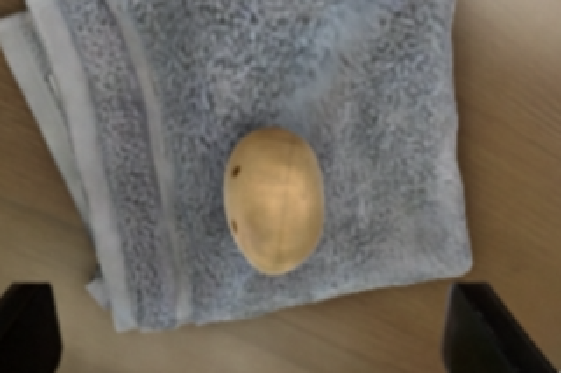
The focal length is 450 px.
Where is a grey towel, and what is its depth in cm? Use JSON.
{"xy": [200, 46], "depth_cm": 16.6}
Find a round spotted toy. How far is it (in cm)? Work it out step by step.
Position in the image: (269, 219)
Edges: (274, 126), (274, 274)
Size in pixels = 274 - 126 = 148 px
Real size ≈ 5.2 cm
Distance from the camera = focal length × real size / size in pixels = 450 × 5.2 / 148 = 15.8 cm
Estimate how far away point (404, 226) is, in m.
0.206
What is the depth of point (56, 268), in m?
0.237
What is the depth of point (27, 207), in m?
0.225
